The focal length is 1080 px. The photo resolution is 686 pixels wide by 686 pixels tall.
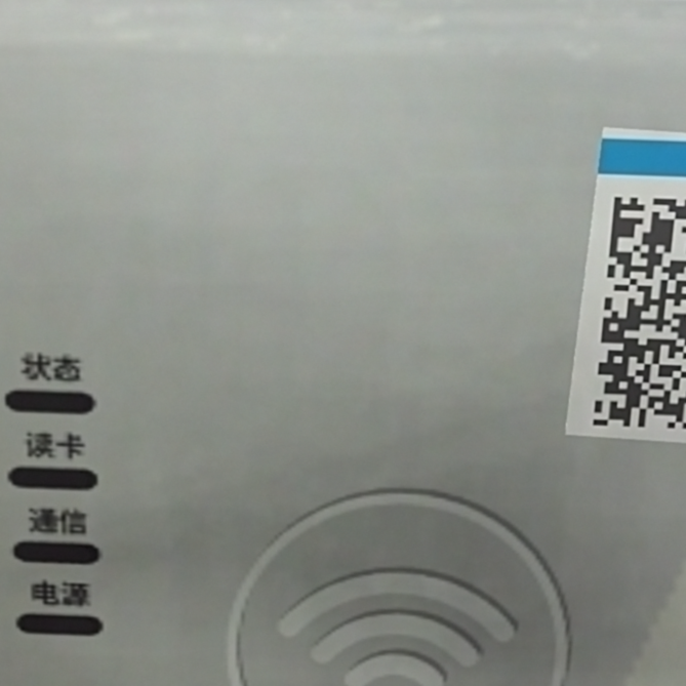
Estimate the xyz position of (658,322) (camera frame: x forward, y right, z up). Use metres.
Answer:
(0.079, 0.023, 0.002)

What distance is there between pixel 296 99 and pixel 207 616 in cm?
4.0

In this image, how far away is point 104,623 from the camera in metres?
0.09

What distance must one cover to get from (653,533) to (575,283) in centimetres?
2.1

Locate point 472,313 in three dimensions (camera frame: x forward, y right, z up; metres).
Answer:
(0.079, 0.009, 0.002)

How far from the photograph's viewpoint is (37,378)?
80 millimetres

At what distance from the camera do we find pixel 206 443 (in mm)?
82

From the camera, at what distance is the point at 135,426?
0.266 feet

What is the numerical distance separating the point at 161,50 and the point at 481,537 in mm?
43

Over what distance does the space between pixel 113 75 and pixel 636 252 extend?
39mm

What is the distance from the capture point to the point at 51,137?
0.08 meters

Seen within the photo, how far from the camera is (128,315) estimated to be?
79 millimetres

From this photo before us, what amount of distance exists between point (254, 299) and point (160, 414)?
11 millimetres

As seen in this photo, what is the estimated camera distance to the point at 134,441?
0.08m

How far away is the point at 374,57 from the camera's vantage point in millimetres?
75

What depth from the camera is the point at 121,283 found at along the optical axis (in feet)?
0.26

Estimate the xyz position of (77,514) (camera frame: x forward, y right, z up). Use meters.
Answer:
(0.083, -0.020, -0.013)

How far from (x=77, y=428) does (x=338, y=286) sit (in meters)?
0.02
